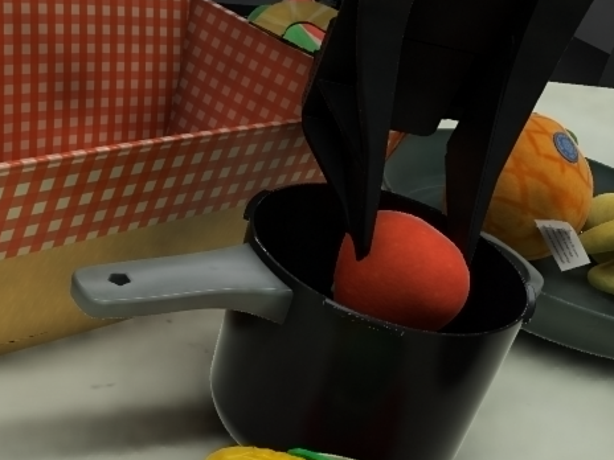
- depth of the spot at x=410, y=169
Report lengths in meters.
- Its depth is about 0.679 m.
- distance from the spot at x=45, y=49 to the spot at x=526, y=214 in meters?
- It comes to 0.277 m.
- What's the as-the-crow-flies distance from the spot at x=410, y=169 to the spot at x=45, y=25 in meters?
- It's about 0.259 m.
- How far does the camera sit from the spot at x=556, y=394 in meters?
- Looks like 0.507 m.
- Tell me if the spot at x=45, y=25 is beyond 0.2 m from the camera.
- Yes.
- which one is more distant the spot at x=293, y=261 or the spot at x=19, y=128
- Looks like the spot at x=19, y=128.
